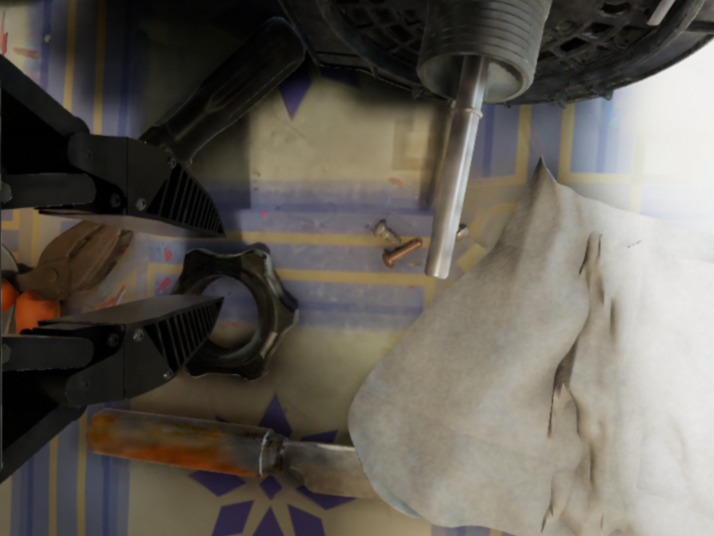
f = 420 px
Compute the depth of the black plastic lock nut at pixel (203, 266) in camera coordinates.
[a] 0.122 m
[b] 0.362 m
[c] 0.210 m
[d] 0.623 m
c

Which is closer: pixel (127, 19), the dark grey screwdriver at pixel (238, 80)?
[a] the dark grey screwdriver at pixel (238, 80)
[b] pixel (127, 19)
a

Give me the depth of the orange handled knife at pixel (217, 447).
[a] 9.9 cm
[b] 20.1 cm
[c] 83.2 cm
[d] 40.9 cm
b

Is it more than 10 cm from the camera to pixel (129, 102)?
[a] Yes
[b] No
a

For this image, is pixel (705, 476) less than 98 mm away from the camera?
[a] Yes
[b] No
b

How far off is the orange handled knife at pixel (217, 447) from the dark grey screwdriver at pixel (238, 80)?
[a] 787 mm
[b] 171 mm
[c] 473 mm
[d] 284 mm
b

